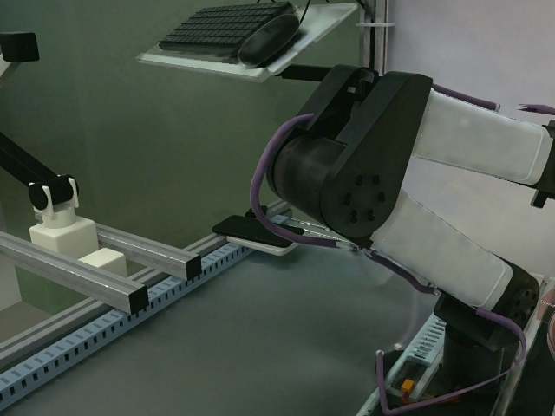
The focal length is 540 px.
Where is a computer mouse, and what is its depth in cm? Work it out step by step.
Pixel: (284, 29)
Edges: (241, 63), (296, 16)
Span in pixels = √((296 − 241)² + (63 − 16)²) = 72 px
Real span ≈ 10.3 cm
Depth = focal length × real span ÷ span in pixels = 540 × 10.3 ÷ 72 = 77.2 cm
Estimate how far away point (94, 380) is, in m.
0.64
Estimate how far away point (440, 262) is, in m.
0.47
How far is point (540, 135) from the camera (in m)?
0.48
